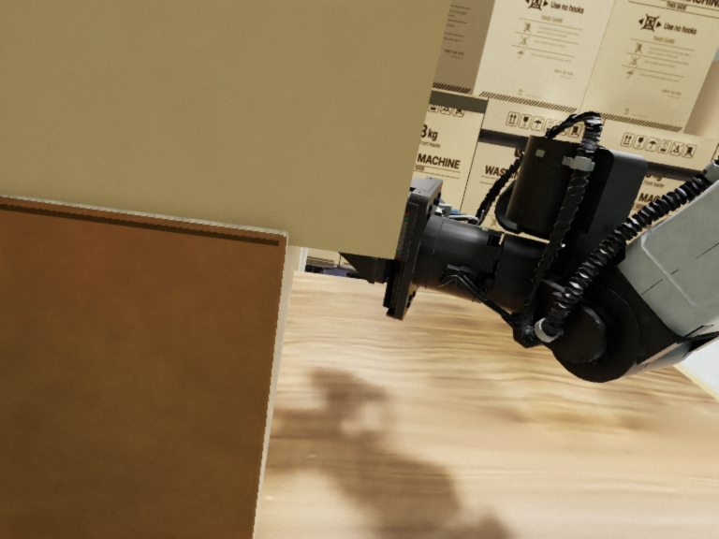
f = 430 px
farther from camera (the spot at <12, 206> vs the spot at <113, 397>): The spot at <113, 397>
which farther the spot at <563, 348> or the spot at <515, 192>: The spot at <515, 192>
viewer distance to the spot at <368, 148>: 19.8 cm
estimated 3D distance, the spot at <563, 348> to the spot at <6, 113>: 29.1 cm
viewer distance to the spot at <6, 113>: 17.8 cm
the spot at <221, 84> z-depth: 18.2 cm
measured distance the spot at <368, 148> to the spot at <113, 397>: 18.2 cm
